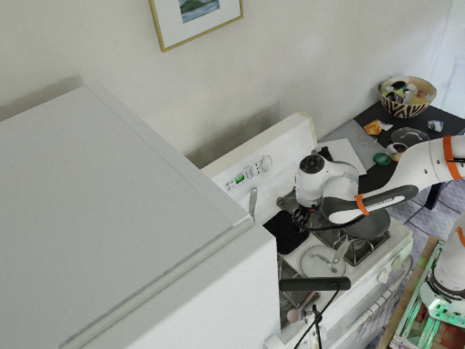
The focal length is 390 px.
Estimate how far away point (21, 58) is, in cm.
108.4
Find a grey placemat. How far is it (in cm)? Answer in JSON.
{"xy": [353, 131], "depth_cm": 229.6}
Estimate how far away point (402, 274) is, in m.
1.586
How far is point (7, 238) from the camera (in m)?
0.725
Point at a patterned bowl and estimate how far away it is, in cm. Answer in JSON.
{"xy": [420, 93], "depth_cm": 234.2}
